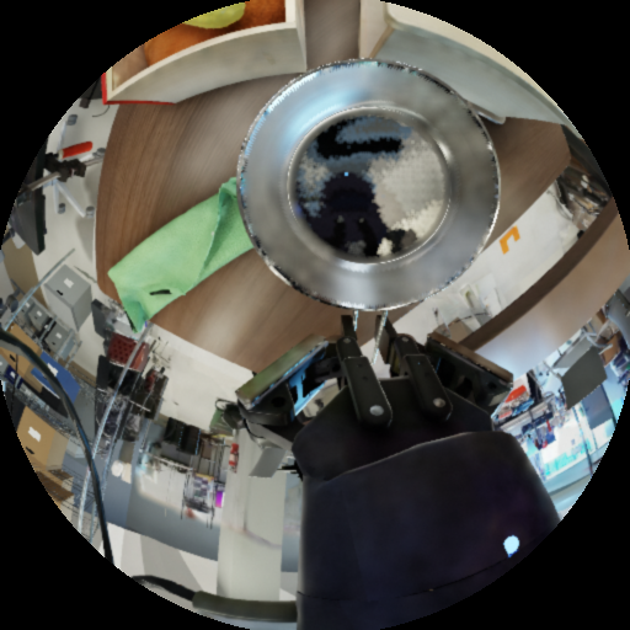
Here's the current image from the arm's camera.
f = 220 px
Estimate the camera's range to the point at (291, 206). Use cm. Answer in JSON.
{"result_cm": 11.2}
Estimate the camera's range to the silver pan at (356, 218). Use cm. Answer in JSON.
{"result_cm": 11.6}
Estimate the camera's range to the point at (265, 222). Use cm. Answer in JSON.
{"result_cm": 10.4}
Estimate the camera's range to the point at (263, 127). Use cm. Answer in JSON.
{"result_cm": 6.8}
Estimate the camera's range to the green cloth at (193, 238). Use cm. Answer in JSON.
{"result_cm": 19.7}
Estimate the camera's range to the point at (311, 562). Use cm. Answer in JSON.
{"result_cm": 2.7}
